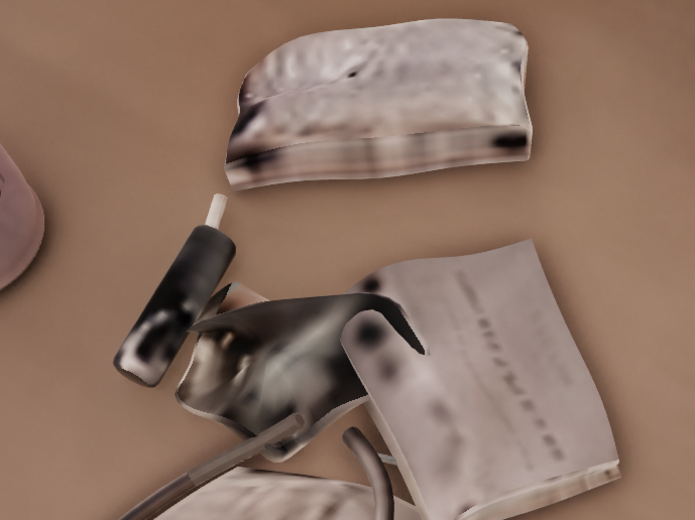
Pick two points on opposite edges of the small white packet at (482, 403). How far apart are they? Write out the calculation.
Actual size ≈ 10.0 cm
Edges: (426, 258), (525, 512)
Size in the image = √((525 - 426)² + (512 - 258)²) = 273 px
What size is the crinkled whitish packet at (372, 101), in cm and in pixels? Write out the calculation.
Actual size ≈ 11.4 cm
Edges: (238, 117), (524, 85)
Size in the image = √((524 - 238)² + (117 - 85)²) = 288 px
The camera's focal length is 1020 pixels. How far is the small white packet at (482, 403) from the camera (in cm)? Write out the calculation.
Distance = focal length · actual size / size in the image = 1020 · 10.0 / 273 = 37.4 cm
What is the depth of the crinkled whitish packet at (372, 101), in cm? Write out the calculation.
Distance = focal length · actual size / size in the image = 1020 · 11.4 / 288 = 40.4 cm
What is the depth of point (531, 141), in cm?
40.9
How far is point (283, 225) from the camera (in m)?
0.42
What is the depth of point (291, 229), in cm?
41.8
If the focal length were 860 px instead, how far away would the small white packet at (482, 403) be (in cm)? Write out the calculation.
Distance = focal length · actual size / size in the image = 860 · 10.0 / 273 = 31.5 cm
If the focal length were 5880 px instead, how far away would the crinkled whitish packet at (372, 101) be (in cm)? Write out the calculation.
Distance = focal length · actual size / size in the image = 5880 · 11.4 / 288 = 232.8 cm
